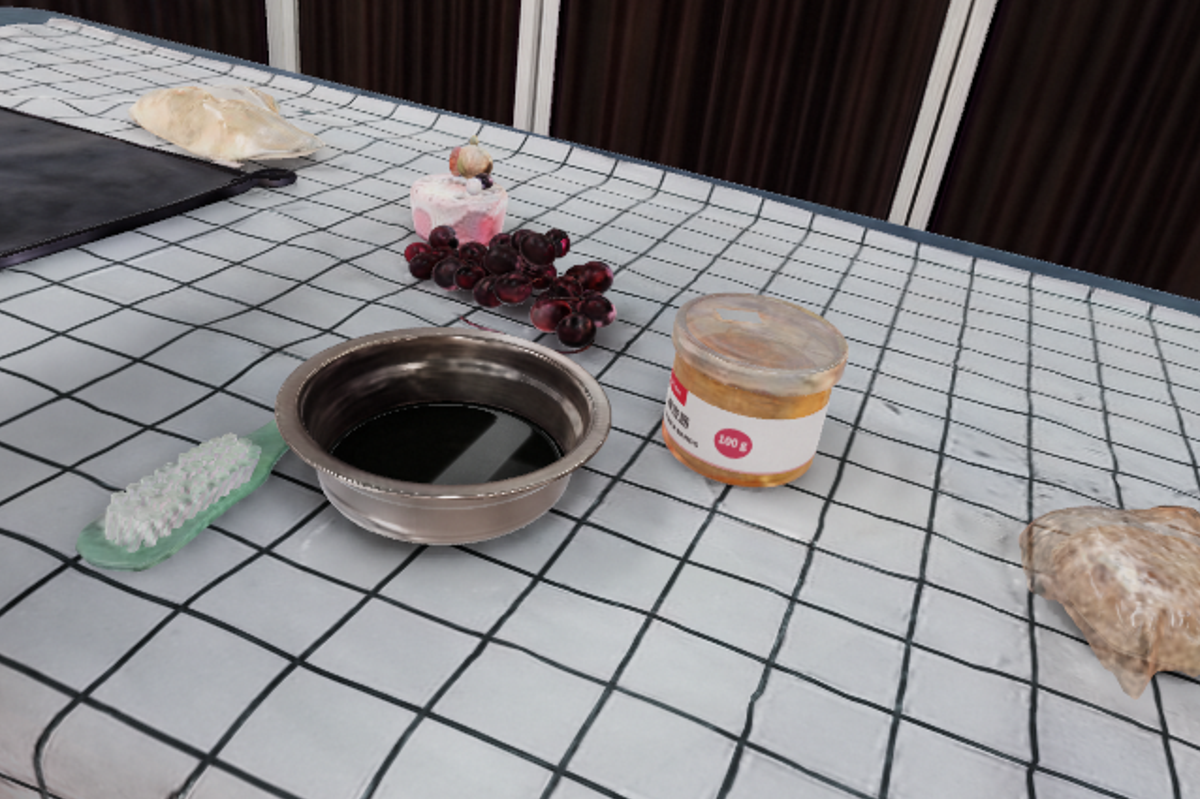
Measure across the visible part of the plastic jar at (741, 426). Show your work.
Actual span ≈ 7.7 cm
Opposite edges: (664, 409), (817, 444)
Apparent span = √((817 - 664)² + (444 - 409)²) = 157 px
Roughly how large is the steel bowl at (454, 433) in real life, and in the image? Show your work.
Actual span ≈ 12.3 cm
Opposite edges: (280, 436), (607, 436)
Apparent span = 607 - 280 = 327 px
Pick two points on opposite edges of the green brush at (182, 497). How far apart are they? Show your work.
Actual span ≈ 3.0 cm
Opposite edges: (164, 466), (202, 531)
Apparent span = √((202 - 164)² + (531 - 466)²) = 75 px
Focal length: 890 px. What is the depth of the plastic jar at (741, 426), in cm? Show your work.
Depth = focal length × actual span / apparent span = 890 × 7.7 / 157 = 43.6 cm
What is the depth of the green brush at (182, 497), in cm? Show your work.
Depth = focal length × actual span / apparent span = 890 × 3.0 / 75 = 35.6 cm
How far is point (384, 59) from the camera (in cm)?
127.0
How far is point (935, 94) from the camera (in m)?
1.03
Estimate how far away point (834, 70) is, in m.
1.05
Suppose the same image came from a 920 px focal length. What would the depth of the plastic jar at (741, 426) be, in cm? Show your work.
Depth = focal length × actual span / apparent span = 920 × 7.7 / 157 = 45.1 cm
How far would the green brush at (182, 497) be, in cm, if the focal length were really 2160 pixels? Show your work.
Depth = focal length × actual span / apparent span = 2160 × 3.0 / 75 = 86.4 cm
